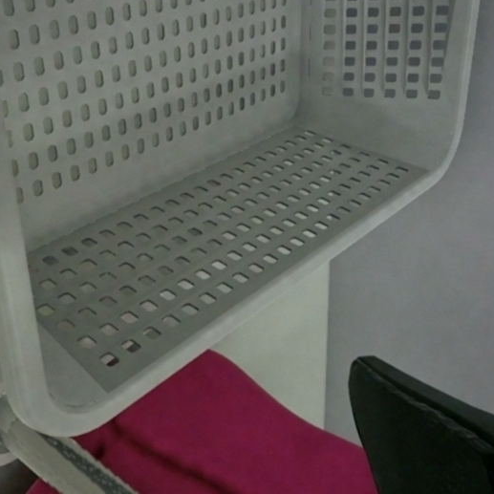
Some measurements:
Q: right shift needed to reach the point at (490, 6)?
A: Yes
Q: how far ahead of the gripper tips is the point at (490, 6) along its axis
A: About 31.9 cm along the axis.
